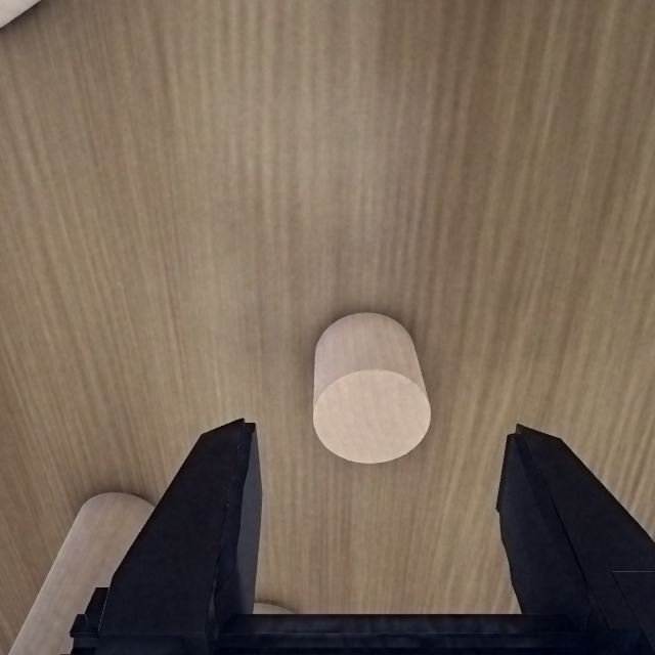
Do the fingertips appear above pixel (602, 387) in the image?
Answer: no
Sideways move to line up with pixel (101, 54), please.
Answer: 6.2 centimetres left
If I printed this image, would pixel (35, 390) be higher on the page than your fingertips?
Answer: yes
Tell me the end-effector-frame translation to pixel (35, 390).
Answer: 10.0 centimetres left, then 1.3 centimetres down, then 4.8 centimetres forward
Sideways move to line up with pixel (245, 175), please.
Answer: 3.2 centimetres left
